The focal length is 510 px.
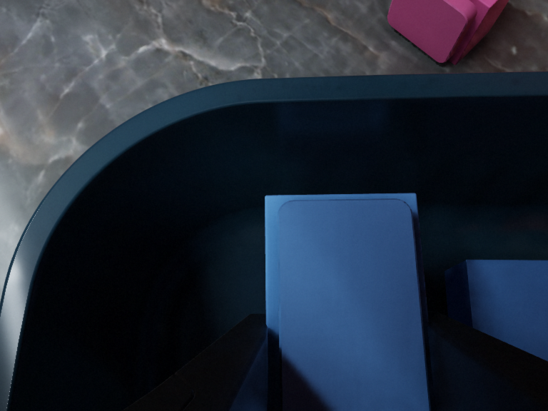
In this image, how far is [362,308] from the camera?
94 millimetres

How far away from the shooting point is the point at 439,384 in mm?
92

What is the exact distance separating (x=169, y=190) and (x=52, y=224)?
0.117 ft

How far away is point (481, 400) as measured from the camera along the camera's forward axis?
0.254ft

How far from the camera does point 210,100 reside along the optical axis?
104mm

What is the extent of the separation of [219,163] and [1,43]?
11.5 cm

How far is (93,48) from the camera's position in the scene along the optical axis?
0.185 m

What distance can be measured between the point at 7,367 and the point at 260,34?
0.139 m

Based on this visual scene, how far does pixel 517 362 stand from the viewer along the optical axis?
76 mm

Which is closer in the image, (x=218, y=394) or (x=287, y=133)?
(x=218, y=394)

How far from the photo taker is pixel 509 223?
159 millimetres

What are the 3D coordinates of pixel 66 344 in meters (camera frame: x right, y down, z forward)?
(-0.045, 0.030, 0.110)

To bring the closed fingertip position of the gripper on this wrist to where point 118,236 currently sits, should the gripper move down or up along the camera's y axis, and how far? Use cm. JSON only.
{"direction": "up", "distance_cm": 2.1}

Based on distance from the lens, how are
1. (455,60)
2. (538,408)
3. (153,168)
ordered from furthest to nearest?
(455,60) > (153,168) > (538,408)

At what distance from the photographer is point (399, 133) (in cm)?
11.9

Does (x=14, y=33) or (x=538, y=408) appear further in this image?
(x=14, y=33)

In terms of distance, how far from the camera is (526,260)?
134 millimetres

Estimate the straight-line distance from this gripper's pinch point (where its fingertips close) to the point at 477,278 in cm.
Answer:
4.8

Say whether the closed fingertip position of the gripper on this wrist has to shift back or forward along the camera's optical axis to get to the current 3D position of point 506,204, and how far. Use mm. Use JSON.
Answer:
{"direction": "forward", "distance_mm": 47}

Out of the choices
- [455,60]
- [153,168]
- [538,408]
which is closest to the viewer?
[538,408]

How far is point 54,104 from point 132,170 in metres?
0.088

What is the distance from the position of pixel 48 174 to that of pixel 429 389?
13.8cm

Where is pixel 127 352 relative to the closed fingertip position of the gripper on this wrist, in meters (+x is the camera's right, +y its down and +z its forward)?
(-0.054, 0.013, 0.033)

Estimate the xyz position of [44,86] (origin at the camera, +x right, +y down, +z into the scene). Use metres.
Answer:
(-0.082, -0.043, 0.181)

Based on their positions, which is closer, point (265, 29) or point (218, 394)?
point (218, 394)

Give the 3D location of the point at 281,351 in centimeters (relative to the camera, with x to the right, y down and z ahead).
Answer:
(0.1, 2.7, 9.2)
